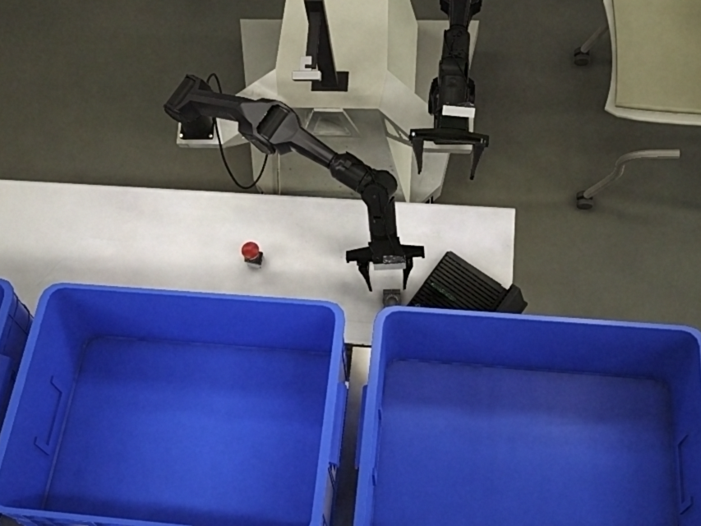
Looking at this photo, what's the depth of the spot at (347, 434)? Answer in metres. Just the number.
1.31
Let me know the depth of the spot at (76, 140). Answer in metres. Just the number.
3.02
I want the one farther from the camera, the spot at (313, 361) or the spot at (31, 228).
spot at (31, 228)
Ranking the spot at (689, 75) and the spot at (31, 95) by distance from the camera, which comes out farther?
spot at (31, 95)
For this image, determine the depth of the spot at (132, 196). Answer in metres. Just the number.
2.12
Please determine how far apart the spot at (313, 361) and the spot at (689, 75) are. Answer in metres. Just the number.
1.53
